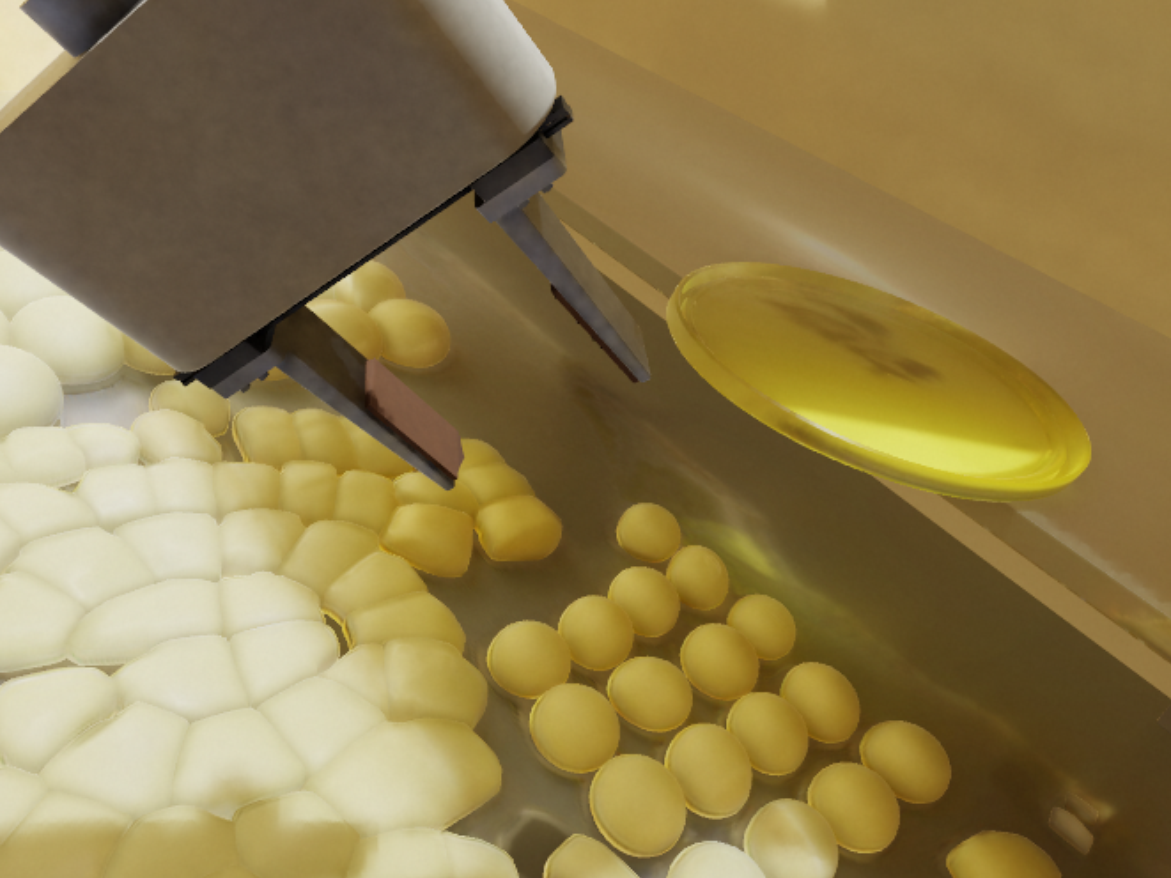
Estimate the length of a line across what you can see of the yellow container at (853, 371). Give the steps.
Actual size ≈ 21.4 cm
Opposite edges: (671, 294), (1082, 470)
Apparent size = √((1082 − 671)² + (470 − 294)²) = 447 px
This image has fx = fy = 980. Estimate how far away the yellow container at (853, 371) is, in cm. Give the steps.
Depth = focal length × actual size / apparent size = 980 × 21.4 / 447 = 46.9 cm
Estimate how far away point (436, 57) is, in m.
0.236
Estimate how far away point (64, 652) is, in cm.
49.7
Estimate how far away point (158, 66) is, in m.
0.232
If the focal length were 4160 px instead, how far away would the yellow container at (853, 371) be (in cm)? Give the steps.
Depth = focal length × actual size / apparent size = 4160 × 21.4 / 447 = 199.2 cm
